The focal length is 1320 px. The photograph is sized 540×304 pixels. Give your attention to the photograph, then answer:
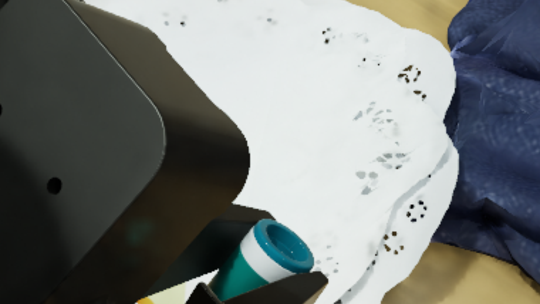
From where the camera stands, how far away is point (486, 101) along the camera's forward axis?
0.612 meters

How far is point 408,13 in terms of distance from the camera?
2.331ft

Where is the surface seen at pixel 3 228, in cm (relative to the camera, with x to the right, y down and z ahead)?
(-4.8, 1.4, 24.2)

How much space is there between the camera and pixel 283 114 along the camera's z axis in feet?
2.153

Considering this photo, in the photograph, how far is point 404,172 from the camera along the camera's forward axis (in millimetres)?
596

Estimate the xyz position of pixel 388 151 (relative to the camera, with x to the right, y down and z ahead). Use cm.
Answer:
(5.5, 0.0, 61.3)

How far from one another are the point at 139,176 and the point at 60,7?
0.036m

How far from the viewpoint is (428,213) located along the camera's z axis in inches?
22.70

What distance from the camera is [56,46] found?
24.2 cm

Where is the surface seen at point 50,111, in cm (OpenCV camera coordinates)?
(-3.9, -0.7, 24.1)

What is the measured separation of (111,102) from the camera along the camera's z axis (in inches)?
9.25

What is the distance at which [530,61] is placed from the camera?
2.084 ft

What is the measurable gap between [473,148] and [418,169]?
34mm

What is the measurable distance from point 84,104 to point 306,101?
0.425m

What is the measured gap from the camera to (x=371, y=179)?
61.4cm
